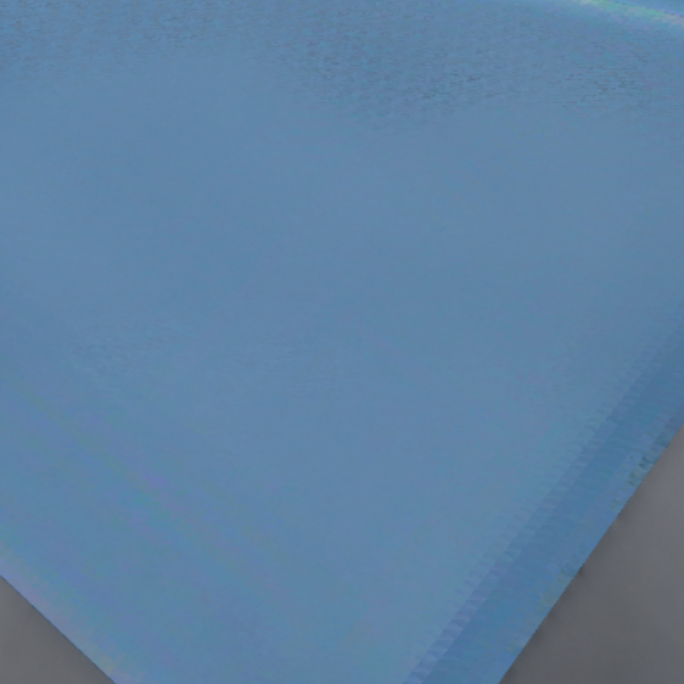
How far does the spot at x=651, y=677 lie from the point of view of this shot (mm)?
156 mm
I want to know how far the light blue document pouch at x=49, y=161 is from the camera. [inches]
8.1 in
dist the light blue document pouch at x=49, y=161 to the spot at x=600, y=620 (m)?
0.132 m
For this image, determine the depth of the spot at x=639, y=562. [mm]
166 mm
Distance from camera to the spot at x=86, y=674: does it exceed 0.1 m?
yes
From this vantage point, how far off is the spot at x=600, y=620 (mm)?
160 mm
